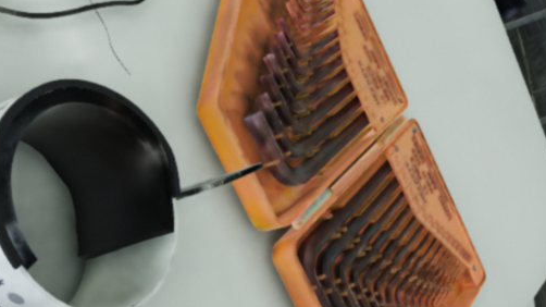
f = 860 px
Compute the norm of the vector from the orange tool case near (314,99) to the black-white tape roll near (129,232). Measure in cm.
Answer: They're about 19.4 cm apart.
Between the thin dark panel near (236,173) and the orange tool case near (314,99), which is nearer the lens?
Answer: The nearer one is the thin dark panel.
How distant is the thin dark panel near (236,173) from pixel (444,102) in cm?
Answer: roughly 34.7 cm
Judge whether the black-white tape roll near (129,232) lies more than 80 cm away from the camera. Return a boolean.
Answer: False
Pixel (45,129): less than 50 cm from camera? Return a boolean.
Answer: True
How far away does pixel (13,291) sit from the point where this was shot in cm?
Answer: About 28.7 cm.
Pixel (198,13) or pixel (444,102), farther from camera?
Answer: That's pixel (444,102).
